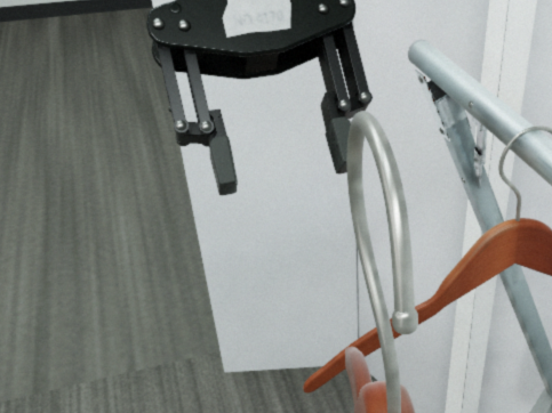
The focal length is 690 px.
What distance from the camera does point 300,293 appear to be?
1.87 m

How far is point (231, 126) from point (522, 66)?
27.50 inches

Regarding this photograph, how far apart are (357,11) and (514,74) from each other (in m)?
0.42

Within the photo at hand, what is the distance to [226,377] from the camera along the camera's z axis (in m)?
2.02

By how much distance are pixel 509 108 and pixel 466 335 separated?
1032mm

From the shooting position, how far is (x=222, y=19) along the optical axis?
0.31 meters

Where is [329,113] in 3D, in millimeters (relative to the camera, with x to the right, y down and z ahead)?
(24, -40, 306)

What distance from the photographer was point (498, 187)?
1.27 metres

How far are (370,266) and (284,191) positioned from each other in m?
1.54

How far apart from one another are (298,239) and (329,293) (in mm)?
201

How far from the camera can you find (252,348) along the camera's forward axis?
78.15 inches

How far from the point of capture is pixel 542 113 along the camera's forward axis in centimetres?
118.1

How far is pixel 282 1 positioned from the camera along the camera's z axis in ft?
1.02

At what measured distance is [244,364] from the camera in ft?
6.63

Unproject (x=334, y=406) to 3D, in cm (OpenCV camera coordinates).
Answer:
(16.2, 56.5, 188.1)

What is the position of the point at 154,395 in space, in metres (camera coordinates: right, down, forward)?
(-0.346, 0.546, 1.987)

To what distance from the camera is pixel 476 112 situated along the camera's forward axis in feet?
1.93
